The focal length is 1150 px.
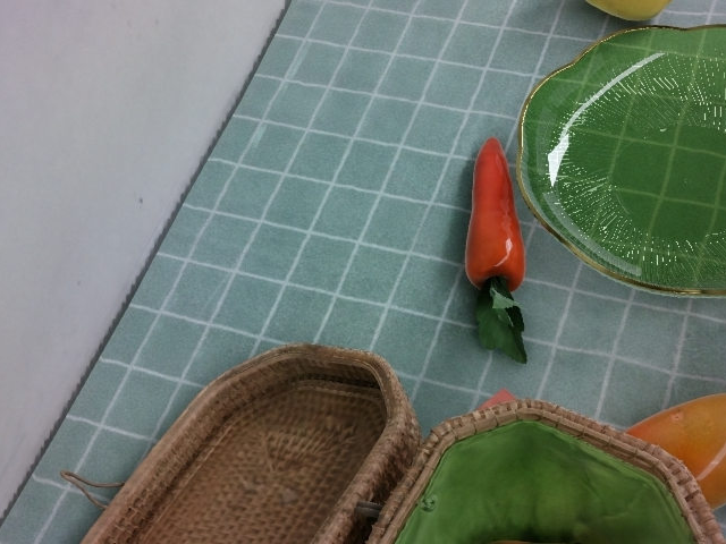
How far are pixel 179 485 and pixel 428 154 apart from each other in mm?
318

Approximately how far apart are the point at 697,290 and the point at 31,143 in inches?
16.77

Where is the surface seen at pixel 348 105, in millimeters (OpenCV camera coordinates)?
(-11, -132, 917)

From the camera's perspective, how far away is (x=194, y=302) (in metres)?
0.824

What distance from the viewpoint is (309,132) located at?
90.6 centimetres

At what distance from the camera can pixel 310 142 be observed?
0.900 metres

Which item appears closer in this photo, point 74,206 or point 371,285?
point 74,206

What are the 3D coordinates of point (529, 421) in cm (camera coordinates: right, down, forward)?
(8.6, 7.7, 59.7)

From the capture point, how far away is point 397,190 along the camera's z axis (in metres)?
0.860

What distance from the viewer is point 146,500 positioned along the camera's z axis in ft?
2.349

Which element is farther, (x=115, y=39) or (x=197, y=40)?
(x=197, y=40)

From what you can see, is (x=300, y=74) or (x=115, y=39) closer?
(x=115, y=39)

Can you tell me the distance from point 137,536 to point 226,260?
22.3cm

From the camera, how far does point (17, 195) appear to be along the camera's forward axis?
0.700 m

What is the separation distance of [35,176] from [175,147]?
0.177m

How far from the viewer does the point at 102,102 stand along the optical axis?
76.7 cm

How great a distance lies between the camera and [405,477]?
59.1 centimetres

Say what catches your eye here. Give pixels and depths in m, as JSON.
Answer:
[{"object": "green plate", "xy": [649, 105], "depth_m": 0.869}, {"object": "red carrot", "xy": [490, 222], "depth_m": 0.786}]
